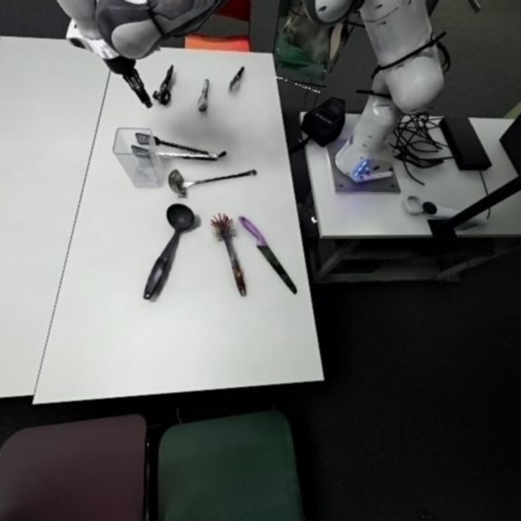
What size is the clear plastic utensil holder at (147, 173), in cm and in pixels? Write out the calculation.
True size ~ 19.0 cm
Opposite edges: (137, 127), (137, 187)
Size in the image = 187 - 127 = 60 px
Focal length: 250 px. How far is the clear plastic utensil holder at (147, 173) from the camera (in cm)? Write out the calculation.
Depth = focal length * true size / size in the image = 250 * 19.0 / 60 = 79.2 cm
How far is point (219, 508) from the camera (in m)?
0.808
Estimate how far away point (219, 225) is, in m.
0.802
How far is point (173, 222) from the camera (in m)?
0.844
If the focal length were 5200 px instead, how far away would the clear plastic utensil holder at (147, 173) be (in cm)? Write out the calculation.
Depth = focal length * true size / size in the image = 5200 * 19.0 / 60 = 1646.7 cm
